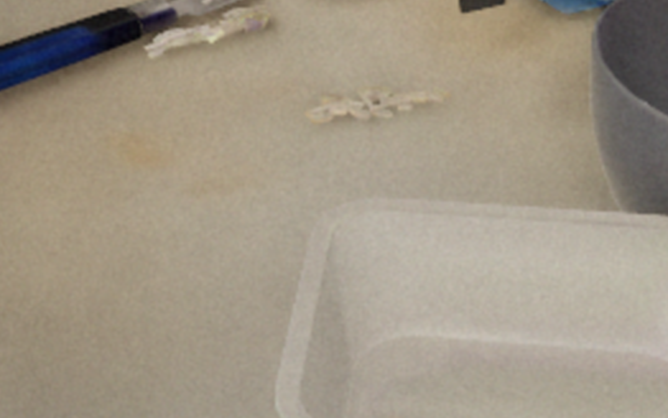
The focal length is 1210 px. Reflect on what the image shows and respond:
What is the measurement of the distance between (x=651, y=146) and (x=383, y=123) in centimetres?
17.5

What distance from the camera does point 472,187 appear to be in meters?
0.533

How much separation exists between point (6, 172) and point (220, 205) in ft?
0.336

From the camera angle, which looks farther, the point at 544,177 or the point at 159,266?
the point at 544,177

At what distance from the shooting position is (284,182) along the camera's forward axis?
538 millimetres

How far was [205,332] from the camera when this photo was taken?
460 mm

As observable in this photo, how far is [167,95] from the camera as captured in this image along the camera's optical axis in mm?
598

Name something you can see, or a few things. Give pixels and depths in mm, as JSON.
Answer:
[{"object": "shredded food", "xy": [327, 103], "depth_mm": 581}]

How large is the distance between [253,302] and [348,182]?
88mm

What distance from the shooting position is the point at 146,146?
1.844ft

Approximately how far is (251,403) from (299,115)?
190 mm

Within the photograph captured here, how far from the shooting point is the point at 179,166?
0.548m

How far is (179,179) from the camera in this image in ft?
1.772

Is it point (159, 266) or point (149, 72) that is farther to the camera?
point (149, 72)

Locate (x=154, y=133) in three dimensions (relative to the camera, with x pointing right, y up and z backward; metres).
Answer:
(-0.085, 0.035, -0.570)

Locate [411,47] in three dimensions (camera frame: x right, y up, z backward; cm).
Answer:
(4.1, 8.5, -63.4)

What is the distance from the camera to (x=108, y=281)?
0.484m
